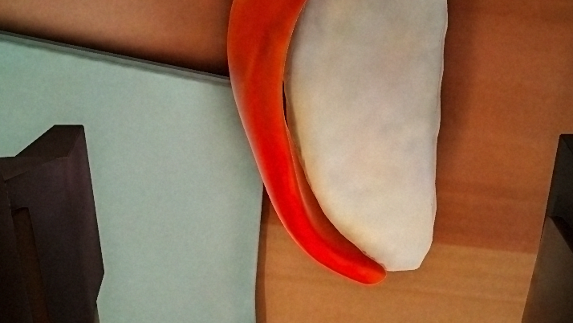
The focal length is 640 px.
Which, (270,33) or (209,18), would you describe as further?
(209,18)

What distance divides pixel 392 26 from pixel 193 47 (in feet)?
0.13

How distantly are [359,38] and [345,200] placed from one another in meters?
0.02

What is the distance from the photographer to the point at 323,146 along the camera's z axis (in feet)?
0.30

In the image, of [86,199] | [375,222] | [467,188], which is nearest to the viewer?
[86,199]

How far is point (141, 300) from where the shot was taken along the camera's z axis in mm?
127

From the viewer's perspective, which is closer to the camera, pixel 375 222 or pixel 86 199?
pixel 86 199

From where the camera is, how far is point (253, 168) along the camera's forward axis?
116 mm

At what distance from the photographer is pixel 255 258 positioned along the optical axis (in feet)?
0.41

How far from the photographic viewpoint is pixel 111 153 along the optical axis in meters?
0.11

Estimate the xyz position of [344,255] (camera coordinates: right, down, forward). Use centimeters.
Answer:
(0.9, 1.4, 9.7)

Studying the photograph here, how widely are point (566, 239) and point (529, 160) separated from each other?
6.0 centimetres

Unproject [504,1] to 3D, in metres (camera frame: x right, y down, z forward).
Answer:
(0.037, -0.027, 0.107)

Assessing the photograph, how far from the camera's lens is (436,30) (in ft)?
0.27

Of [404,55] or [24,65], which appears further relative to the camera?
[24,65]

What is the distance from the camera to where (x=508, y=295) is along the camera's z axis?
0.432 feet

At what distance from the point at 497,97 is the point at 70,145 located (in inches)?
3.02

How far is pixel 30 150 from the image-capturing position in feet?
0.22

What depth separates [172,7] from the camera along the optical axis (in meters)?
0.11

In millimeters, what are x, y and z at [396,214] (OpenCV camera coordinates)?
(16, 8, 95)

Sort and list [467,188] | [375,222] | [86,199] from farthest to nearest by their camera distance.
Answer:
[467,188], [375,222], [86,199]

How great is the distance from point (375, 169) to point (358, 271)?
1.6 cm
